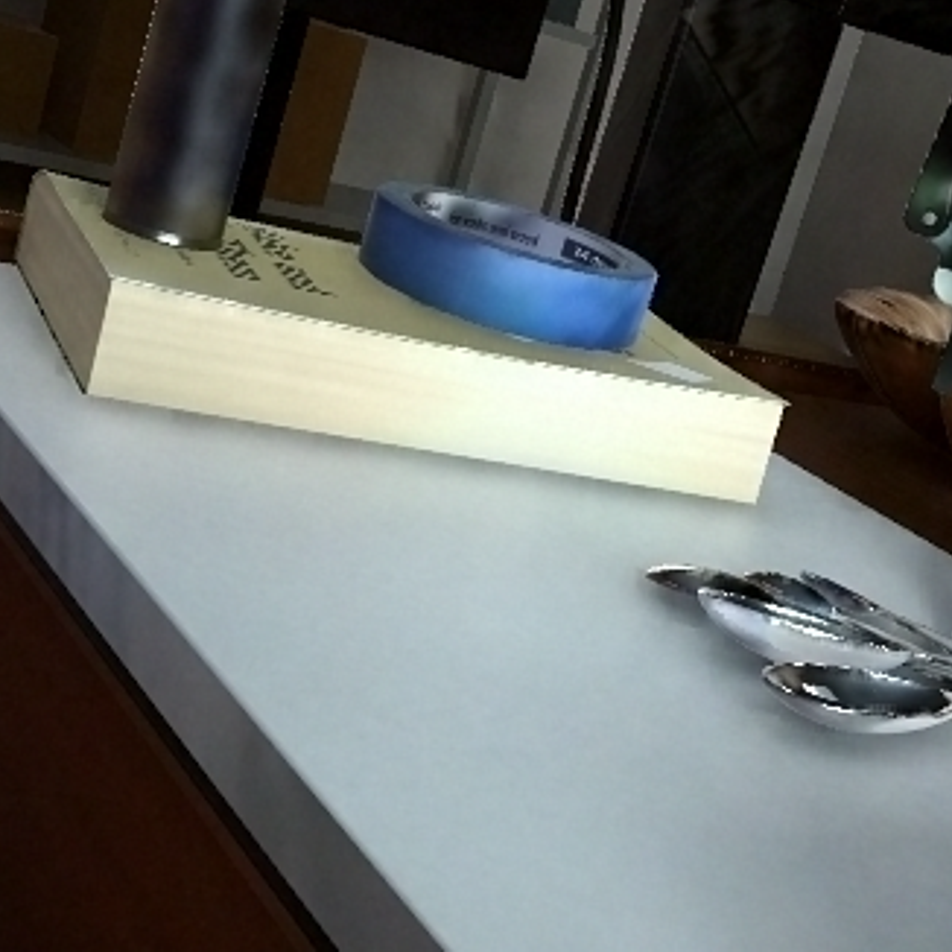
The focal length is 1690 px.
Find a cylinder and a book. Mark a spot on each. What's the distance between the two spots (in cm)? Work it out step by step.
Cylinder: at (170, 97), depth ~ 46.2 cm
Book: at (319, 372), depth ~ 45.4 cm
Gap in the image plane ~ 8.7 cm
Depth gap = 46.2 - 45.4 = 0.8 cm
Distance = sqrt(gap in the image plane**2 + depth gap**2) = sqrt(8.7**2 + 0.8**2) = 8.7 cm
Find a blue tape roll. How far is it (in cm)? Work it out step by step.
Position in the image: (494, 275)
Opposite edges: (366, 224), (644, 310)
Size in pixels = sqrt((644 - 366)**2 + (310 - 224)**2) = 291 px
Actual size ~ 9.0 cm
Distance = focal length * actual size / size in pixels = 1690 * 9.0 / 291 = 52.3 cm
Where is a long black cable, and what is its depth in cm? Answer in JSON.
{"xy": [588, 121], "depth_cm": 83.2}
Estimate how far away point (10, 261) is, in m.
0.54
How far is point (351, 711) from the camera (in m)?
0.30
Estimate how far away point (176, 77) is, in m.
0.46
